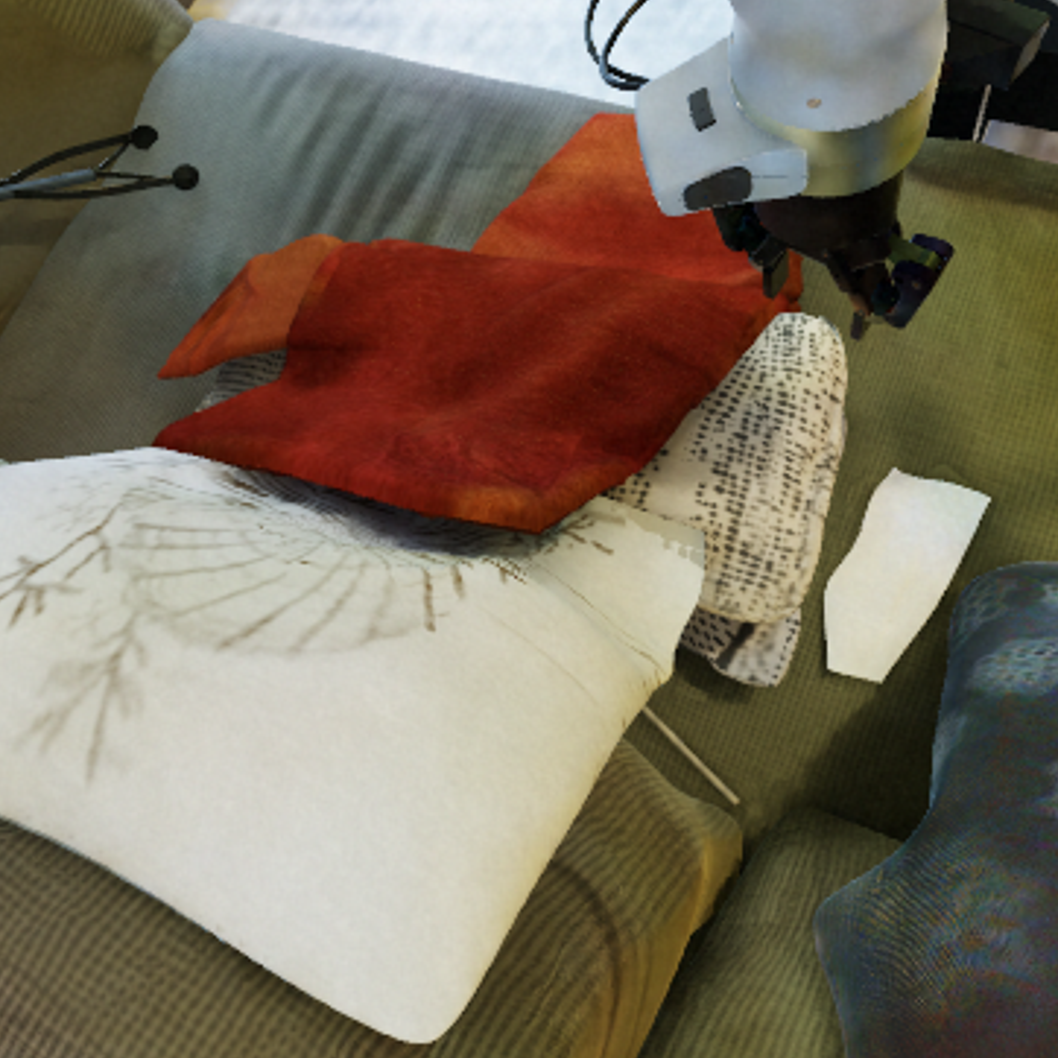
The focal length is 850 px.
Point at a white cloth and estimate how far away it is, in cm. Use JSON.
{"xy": [936, 521], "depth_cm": 71.8}
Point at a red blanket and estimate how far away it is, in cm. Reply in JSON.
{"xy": [425, 340], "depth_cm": 67.7}
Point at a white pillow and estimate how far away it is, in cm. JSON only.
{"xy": [4, 626], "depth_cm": 37.5}
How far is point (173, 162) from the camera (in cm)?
108.2
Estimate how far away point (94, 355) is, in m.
1.005
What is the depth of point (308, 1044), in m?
0.327
